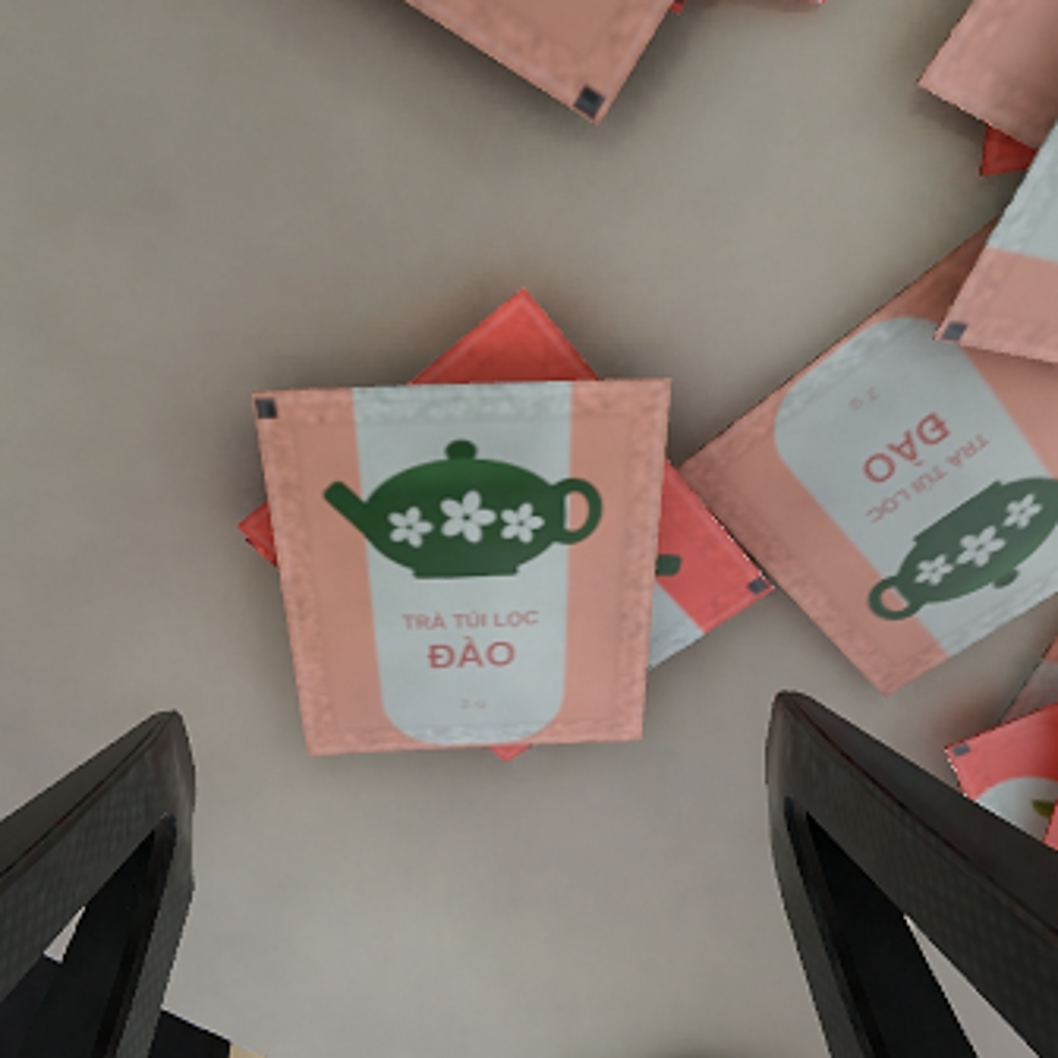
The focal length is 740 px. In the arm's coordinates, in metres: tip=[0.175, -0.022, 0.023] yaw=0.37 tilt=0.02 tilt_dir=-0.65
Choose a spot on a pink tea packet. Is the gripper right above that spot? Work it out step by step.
Pink tea packet: at (489, 514)
Spot straight below the gripper: (468, 591)
Offset right in the image ~ 0.004 m
Offset up in the image ~ 0.015 m
Image right, in the arm's axes = (cos(yaw), sin(yaw)) = (cos(0.37), sin(0.37)) = (0.932, 0.362)
Image up, in the arm's axes = (-sin(yaw), cos(yaw)) = (-0.362, 0.932)
Move = offset right * image right + offset up * image up = 0.004 * (0.932, 0.362) + 0.015 * (-0.362, 0.932) = (-0.002, 0.015) m
Target = tip + move = (0.175, -0.022) + (-0.002, 0.015) = (0.173, -0.007) m
Distance to move = sqrt((-0.002)**2 + 0.015**2) = 0.015 m
Lined up (within 0.02 m)? 0.015 < 0.02, so yes
